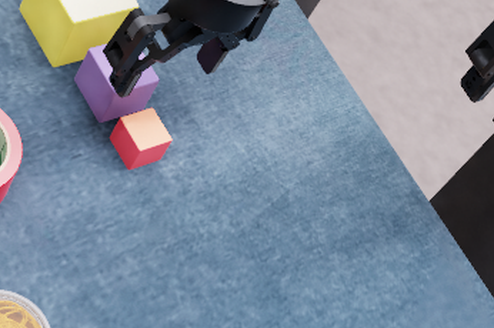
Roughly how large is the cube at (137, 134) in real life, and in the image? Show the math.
Physical span: about 5.1 cm
Edges: (126, 115), (154, 161)
Span in the image = sqrt((154 - 126)^2 + (161 - 115)^2) = 54 px
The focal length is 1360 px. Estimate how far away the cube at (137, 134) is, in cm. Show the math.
Distance = focal length * physical span / span in the image = 1360 * 5.1 / 54 = 128.4 cm
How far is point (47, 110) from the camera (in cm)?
124.3
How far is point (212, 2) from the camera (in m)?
1.046
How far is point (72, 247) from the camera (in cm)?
117.6
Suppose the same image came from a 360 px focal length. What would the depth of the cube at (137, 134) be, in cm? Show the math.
Distance = focal length * physical span / span in the image = 360 * 5.1 / 54 = 34.0 cm
